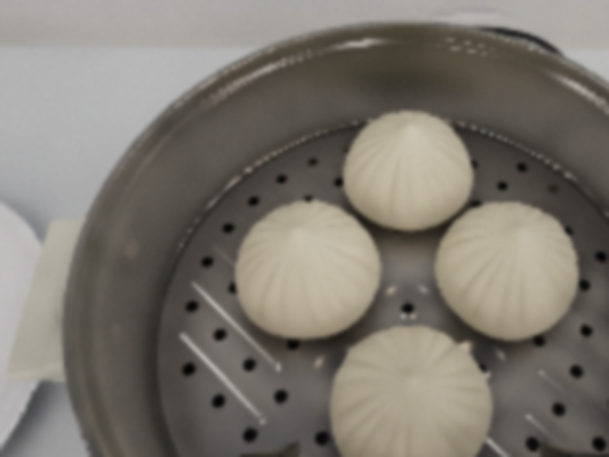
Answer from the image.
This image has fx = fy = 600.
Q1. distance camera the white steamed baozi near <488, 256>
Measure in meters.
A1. around 0.290 meters

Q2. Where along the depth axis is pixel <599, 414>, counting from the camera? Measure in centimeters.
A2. around 28.4 centimeters

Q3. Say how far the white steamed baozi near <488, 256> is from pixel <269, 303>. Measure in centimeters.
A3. around 11.1 centimeters

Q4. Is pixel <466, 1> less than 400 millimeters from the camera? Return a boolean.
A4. false

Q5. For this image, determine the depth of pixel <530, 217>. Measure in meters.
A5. around 0.296 meters

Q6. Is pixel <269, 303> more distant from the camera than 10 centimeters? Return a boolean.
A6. true

